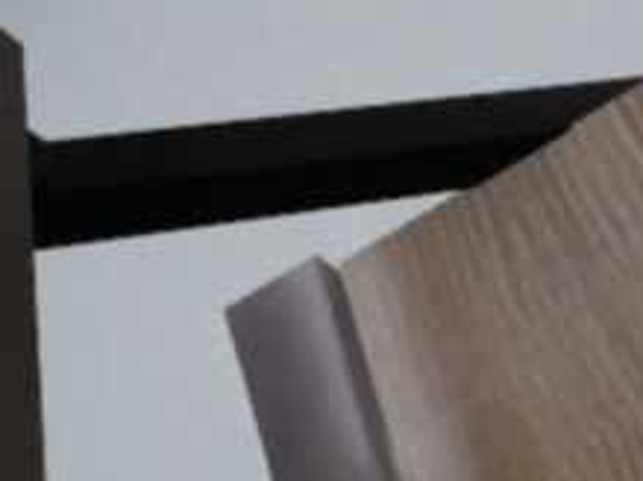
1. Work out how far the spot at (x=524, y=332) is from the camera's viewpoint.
Roughly 22.4 centimetres
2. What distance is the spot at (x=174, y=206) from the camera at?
Roughly 23.1 centimetres
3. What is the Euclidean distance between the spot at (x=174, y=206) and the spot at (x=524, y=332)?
Roughly 9.7 centimetres
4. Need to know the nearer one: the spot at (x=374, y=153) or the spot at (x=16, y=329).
The spot at (x=16, y=329)
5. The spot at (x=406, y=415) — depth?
Roughly 23.3 centimetres
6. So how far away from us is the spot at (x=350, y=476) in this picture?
Roughly 22.0 centimetres
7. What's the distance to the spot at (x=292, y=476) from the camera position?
Roughly 23.0 centimetres
